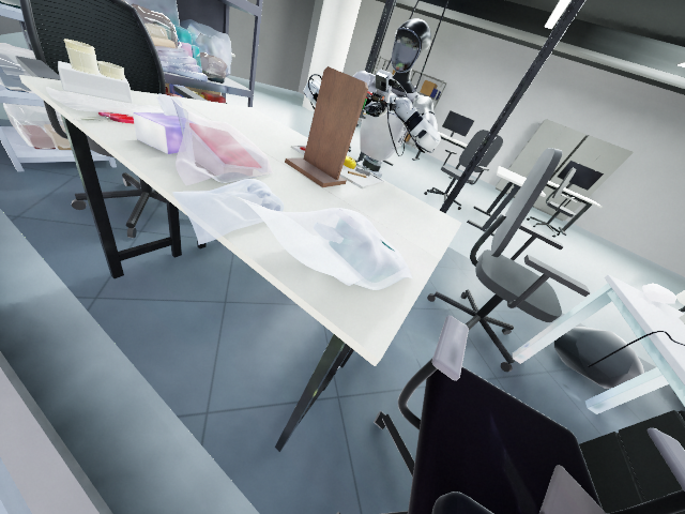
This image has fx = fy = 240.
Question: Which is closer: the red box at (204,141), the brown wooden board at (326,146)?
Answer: The red box is closer.

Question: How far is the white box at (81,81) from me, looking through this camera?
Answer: Around 703mm.

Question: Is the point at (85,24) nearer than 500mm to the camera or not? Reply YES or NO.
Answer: NO

